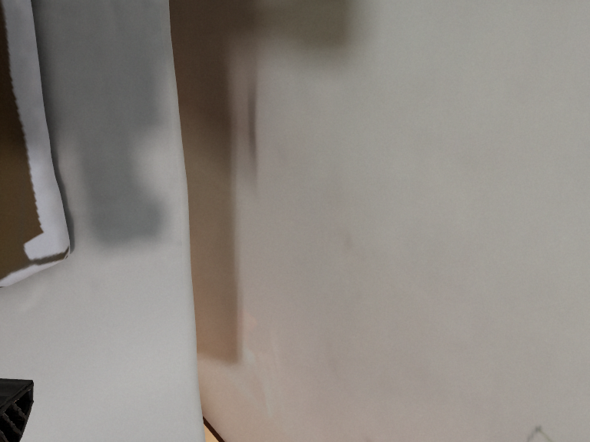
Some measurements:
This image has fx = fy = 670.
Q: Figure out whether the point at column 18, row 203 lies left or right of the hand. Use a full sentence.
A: Compared with the jaws, the point at column 18, row 203 is off to the left.
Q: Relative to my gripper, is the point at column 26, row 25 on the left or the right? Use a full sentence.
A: With the gripper as reference, the point at column 26, row 25 sits to the left.
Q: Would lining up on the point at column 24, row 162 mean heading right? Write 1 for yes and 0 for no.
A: 0
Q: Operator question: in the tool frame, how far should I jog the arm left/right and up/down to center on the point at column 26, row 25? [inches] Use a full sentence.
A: To center the point at column 26, row 25 on the tool axis, the gripper moves 1.7 inches left and 2.4 inches up.
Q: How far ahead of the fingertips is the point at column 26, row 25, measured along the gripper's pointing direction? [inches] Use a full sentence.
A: Depth-wise, along the approach, the point at column 26, row 25 lies in front of the fingers by 3.6 inches.
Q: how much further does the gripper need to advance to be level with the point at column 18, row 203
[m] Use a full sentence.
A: In the gripper's forward direction, the gap from the tips to the point at column 18, row 203 measures 0.109 meters.
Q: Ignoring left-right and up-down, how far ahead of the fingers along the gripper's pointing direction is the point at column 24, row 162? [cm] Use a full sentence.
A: The forward distance from the fingertips along the tool axis to the point at column 24, row 162 is 10.6 centimeters.
